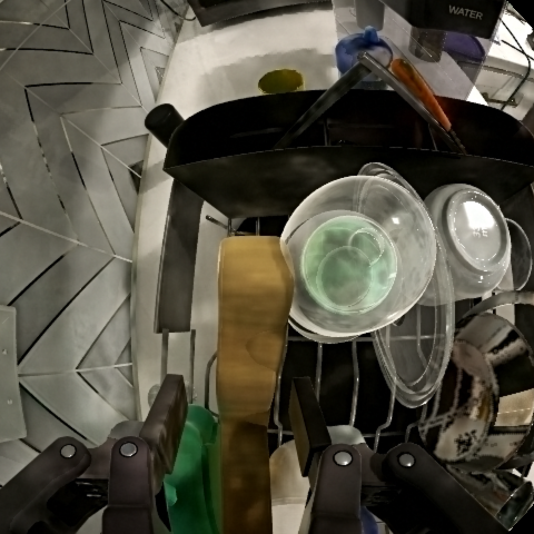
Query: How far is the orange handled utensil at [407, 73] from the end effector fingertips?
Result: ~19.7 cm
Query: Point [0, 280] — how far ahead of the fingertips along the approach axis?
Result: ~6.3 cm
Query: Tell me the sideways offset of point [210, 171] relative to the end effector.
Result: Left 2.2 cm
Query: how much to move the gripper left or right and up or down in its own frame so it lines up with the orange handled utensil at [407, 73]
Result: Right 10.0 cm, up 16.5 cm
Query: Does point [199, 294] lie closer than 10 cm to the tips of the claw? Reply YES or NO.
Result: NO
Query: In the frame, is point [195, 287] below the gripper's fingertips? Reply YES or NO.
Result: NO
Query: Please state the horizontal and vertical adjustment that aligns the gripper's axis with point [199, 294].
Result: Left 5.7 cm, down 3.4 cm
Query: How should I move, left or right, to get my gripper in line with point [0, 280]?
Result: Left
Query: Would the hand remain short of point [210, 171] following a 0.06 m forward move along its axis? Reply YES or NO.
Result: YES
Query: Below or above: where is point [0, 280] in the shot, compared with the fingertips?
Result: Above
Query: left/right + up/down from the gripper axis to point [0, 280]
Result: Left 22.2 cm, up 2.7 cm
